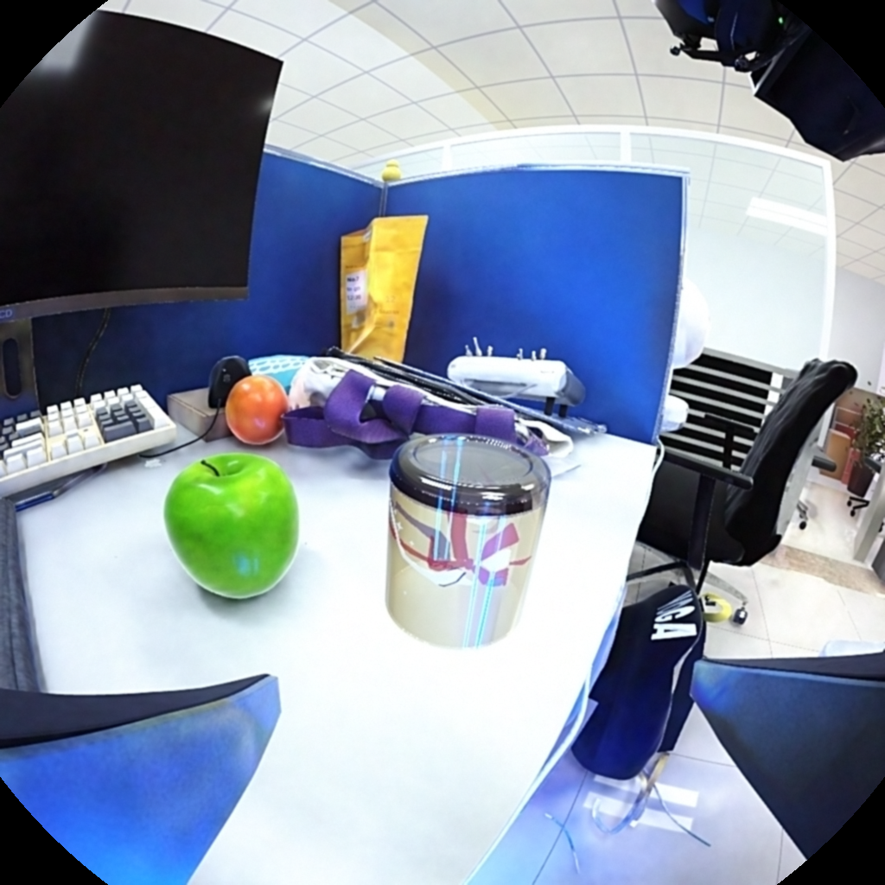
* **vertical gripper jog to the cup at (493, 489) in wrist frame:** 0.04 metres up
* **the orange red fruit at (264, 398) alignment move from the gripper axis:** 0.20 metres left and 0.14 metres up
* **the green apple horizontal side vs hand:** left
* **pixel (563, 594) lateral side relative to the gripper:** right
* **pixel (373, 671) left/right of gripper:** left
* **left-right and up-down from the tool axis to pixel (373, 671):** 0.04 metres left and 0.04 metres down
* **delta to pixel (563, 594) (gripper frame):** 0.06 metres right, 0.02 metres down and 0.16 metres forward
